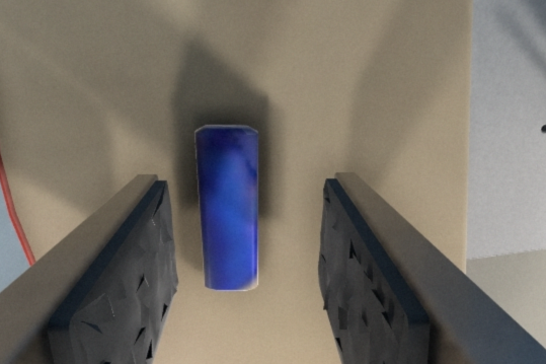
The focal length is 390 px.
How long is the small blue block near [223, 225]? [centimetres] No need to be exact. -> Approx. 4 cm
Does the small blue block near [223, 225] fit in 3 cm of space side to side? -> Yes
